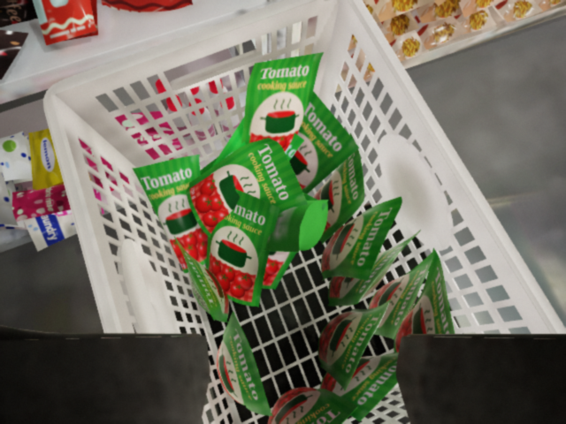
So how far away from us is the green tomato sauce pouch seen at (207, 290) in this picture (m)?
About 0.519m

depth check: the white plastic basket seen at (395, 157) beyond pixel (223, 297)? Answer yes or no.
No

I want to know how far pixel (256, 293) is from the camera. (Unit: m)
About 0.607m

